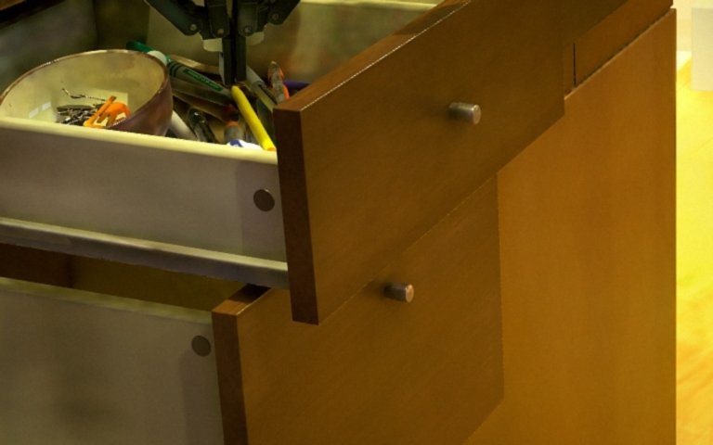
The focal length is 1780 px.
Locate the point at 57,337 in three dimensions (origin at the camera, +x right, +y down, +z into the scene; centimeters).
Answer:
(-17.9, 6.9, 106.4)

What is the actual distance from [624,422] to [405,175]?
1.375 m

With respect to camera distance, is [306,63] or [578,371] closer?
[306,63]

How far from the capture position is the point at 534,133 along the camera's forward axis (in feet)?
3.847

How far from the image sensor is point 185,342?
101.7cm

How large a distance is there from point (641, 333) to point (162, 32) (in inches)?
46.65

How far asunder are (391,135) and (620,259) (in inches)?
50.29

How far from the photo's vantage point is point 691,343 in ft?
9.941

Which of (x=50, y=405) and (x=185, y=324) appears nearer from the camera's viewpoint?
(x=185, y=324)

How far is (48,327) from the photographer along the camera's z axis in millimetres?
1064

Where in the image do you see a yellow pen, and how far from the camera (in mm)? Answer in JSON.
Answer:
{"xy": [237, 94], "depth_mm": 1219}

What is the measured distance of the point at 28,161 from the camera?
1.024 m

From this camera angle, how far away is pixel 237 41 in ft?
3.786

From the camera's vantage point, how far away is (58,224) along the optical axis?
1032 millimetres

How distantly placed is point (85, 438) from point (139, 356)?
80 mm

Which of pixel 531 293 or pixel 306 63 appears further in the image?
pixel 531 293

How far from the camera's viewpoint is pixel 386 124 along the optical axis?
980 millimetres

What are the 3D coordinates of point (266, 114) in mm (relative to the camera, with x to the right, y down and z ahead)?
(-60, -73, 1199)
